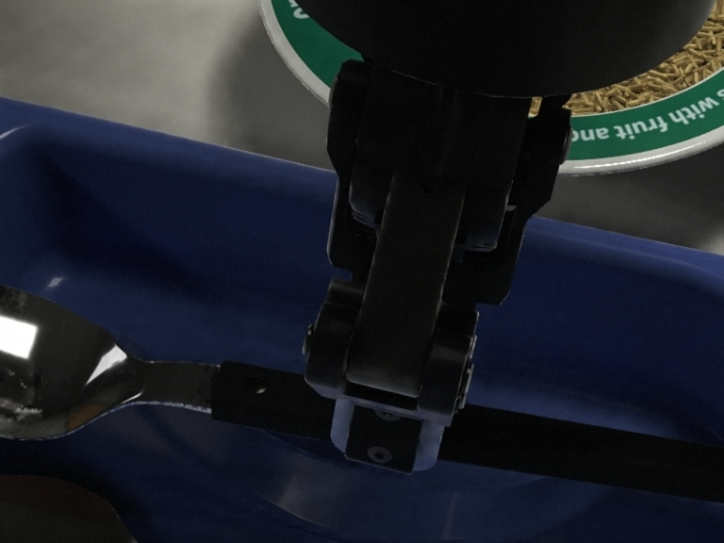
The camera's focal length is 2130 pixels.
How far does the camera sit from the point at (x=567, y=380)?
55.7cm
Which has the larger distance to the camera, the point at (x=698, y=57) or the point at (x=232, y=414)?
the point at (x=698, y=57)
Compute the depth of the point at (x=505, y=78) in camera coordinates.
31.5cm
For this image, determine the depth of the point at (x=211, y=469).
52.5cm
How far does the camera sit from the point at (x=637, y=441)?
43.0cm
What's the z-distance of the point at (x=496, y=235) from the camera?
34.4cm
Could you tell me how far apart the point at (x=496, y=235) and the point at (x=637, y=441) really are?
10.1cm
